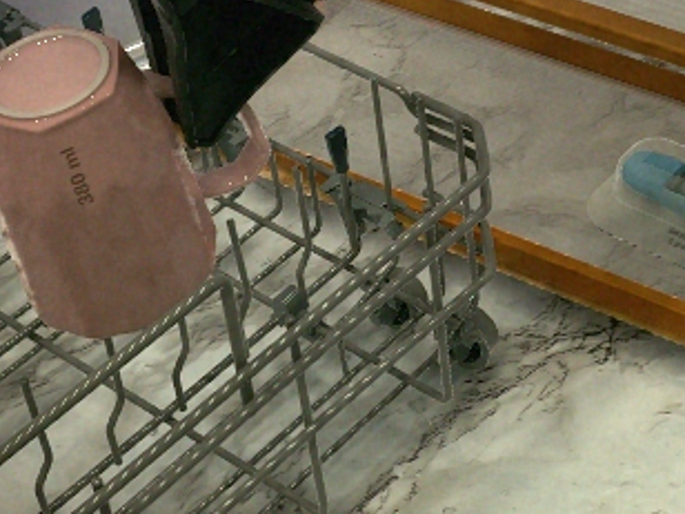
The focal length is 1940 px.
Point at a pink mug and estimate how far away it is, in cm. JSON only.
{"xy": [110, 161], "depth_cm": 76.3}
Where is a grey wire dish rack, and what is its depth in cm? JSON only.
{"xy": [472, 346], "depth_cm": 98.7}
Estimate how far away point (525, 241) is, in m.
1.028
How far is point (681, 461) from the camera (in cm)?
93.8
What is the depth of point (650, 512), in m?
0.915
